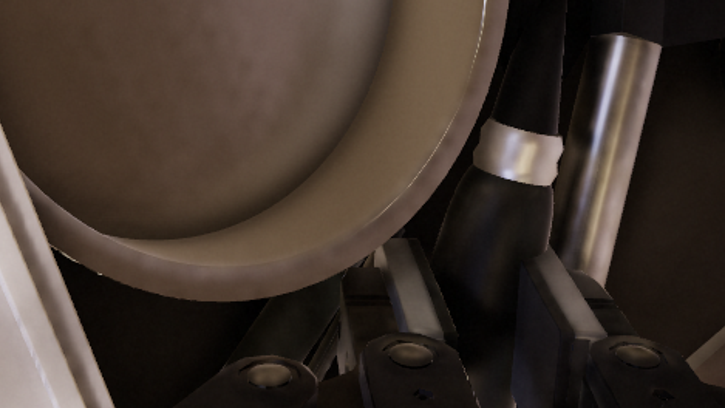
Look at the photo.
So which is further, the surface at (640, 116) or the surface at (61, 187)? Reply in plain English. -> The surface at (640, 116) is deeper.
So how far away from us is the surface at (212, 297) in this picture? Reply in plain English. -> Its depth is about 12.3 cm.
How far is the surface at (450, 3) from where the picture was taken? Reply in plain English. -> 15.6 cm.
